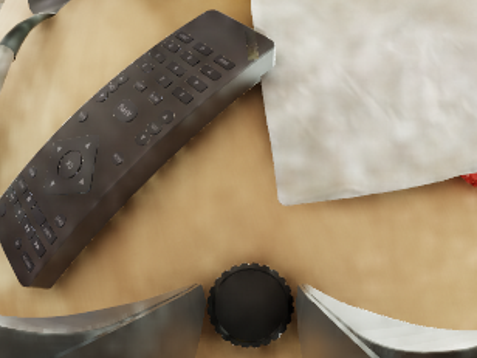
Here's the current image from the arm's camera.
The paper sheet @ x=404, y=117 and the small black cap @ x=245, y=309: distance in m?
0.112

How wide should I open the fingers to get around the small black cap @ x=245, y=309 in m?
0.031

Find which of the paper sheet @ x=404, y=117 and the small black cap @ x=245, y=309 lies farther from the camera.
paper sheet

